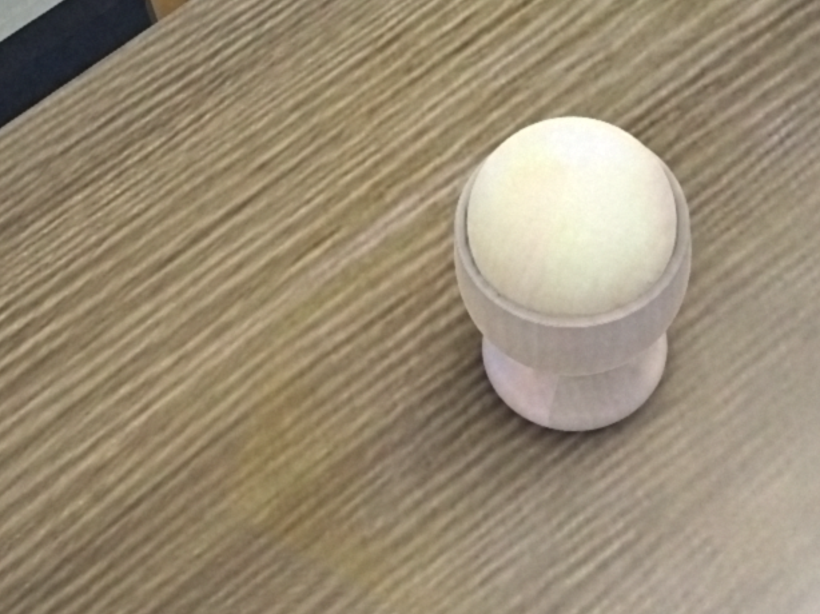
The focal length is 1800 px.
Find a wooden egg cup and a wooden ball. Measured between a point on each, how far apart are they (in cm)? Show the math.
Wooden egg cup: at (546, 382), depth ≈ 40.3 cm
Wooden ball: at (600, 227), depth ≈ 34.5 cm
Difference across the image ≈ 3.5 cm
Depth difference = 40.3 - 34.5 = 5.8 cm
Straight-line distance = √(difference across the image² + depth difference²) = √(3.5² + 5.8²) = 6.8 cm
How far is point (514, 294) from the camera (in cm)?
35.5
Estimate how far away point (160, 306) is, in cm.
42.8
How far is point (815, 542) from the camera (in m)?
0.391
